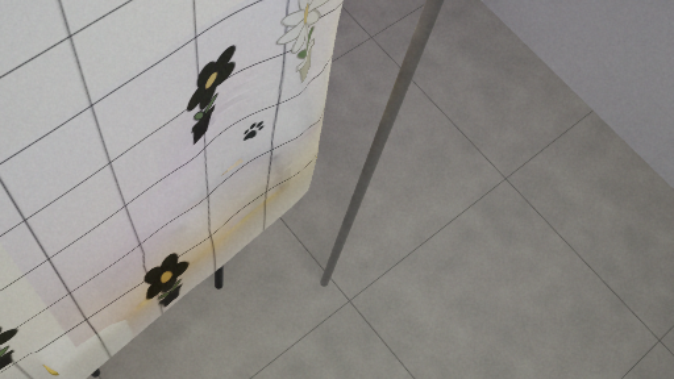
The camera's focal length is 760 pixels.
Work out how far pixel (286,266) is from the camera's viewpoint. No need to be exact. Answer in a sentence. Its depth is about 2.0 meters.
the depth at pixel (500,220)? No need to be exact. Tell me briefly. 2.1 meters.
depth of pixel (190,366)
No need to be exact. Answer in a sentence. It's roughly 1.8 meters from the lens.
What is the distance between the camera and pixel (357,109)? No need to be exact. Answer in a sentence. It's 2.2 meters away.
So how far away from us is pixel (465,61) in this picture? No need to be exact. Tell me briefly. About 2.4 meters from the camera.
If I'm looking through this camera, how far away is pixel (403,320)? No need to be exact. Tell me briefly. Roughly 2.0 meters from the viewpoint.
